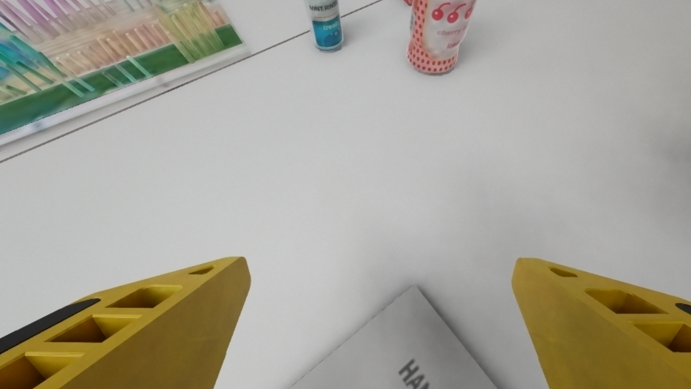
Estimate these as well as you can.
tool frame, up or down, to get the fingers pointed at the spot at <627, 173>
In the gripper's own frame, pointing straight at the spot at <627, 173> requires the gripper to move down.
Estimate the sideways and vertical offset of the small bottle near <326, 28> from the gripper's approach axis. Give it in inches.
You'd move 2.5 inches to the left and 3.4 inches up.
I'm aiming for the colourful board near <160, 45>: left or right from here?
Left, that's it.
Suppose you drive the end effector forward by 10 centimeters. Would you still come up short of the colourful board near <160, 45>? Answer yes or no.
Yes.
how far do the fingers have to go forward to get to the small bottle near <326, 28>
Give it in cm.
Something like 27.8 centimeters.
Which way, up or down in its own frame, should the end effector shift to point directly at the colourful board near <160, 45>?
Go up.
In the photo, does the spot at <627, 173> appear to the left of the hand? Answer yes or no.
No.
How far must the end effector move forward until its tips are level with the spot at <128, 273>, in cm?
Roughly 8.7 centimeters ahead of the tips.
